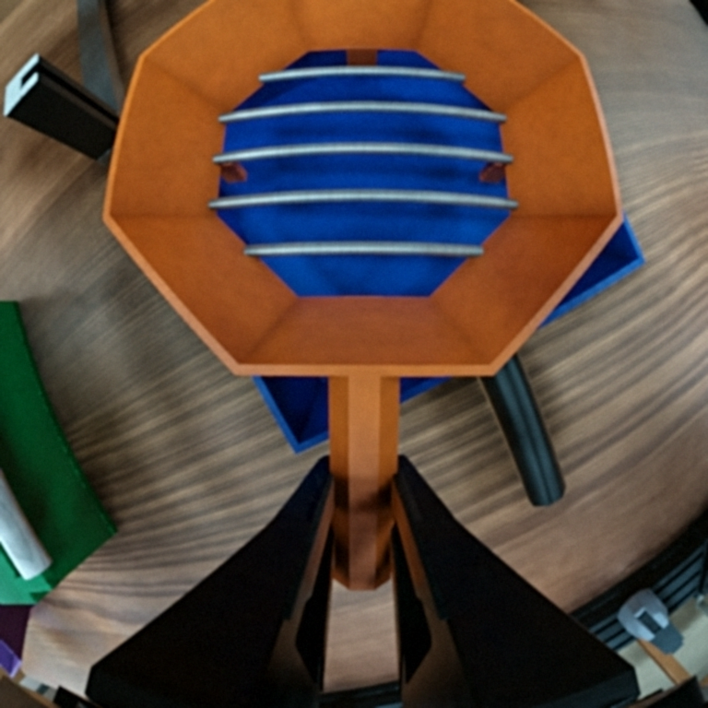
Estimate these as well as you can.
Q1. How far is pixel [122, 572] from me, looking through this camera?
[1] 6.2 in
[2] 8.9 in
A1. 1

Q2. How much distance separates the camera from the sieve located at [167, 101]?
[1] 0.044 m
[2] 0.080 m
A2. 2

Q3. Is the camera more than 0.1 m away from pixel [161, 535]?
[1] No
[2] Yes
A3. 2

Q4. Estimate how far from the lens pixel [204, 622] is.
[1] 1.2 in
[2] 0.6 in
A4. 1

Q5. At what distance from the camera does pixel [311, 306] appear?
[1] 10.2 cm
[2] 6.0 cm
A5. 1

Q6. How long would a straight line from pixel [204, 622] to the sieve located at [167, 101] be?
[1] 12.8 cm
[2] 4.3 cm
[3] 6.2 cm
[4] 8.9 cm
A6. 1

